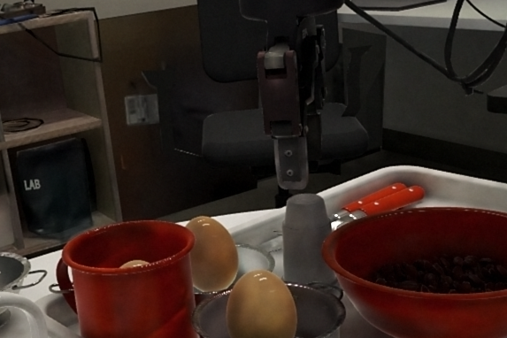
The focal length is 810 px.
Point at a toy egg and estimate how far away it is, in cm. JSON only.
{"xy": [253, 318], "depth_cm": 50.1}
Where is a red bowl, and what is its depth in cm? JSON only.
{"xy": [410, 229], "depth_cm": 62.5}
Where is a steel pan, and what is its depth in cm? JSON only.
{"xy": [321, 313], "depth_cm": 54.7}
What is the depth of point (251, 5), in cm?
56.8
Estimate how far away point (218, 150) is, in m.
2.15
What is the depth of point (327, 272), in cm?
63.4
